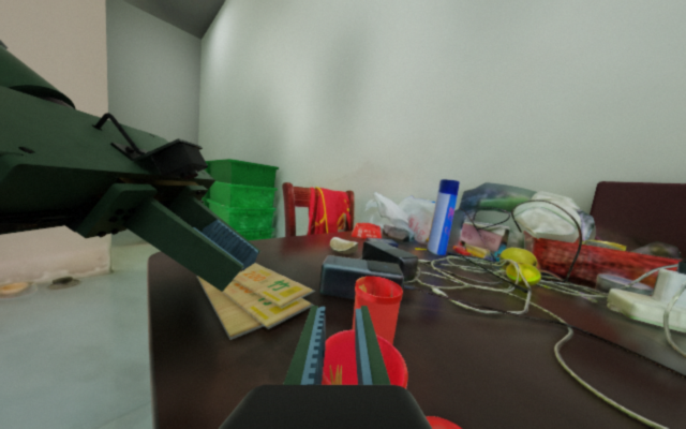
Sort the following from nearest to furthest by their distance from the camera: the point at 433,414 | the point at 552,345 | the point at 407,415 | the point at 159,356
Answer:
the point at 407,415, the point at 433,414, the point at 159,356, the point at 552,345

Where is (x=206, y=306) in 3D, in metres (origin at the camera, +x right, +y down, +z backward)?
(-0.177, 0.119, -0.267)

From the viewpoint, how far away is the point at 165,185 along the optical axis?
15.9cm

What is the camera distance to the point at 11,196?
9.1cm

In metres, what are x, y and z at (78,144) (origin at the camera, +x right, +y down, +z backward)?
(-0.154, -0.041, -0.120)

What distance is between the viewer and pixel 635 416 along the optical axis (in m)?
0.175

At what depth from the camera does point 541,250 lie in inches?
20.76

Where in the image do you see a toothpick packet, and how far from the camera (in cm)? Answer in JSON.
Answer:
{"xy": [280, 292], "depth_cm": 28.8}

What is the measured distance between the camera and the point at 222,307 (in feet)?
0.848

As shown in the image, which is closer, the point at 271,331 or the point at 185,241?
the point at 185,241

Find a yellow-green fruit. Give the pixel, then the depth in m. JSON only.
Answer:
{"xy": [532, 280], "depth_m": 0.435}

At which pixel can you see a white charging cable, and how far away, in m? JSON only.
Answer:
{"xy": [650, 422], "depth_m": 0.170}

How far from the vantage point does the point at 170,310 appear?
0.824ft

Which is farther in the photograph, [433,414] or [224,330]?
[224,330]

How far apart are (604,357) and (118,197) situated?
1.648ft

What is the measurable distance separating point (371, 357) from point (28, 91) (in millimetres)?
270

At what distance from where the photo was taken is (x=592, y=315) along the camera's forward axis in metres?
0.354

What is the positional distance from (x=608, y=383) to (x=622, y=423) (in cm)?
5.7

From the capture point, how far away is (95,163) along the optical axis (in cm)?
11.7

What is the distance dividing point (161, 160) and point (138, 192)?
32 mm
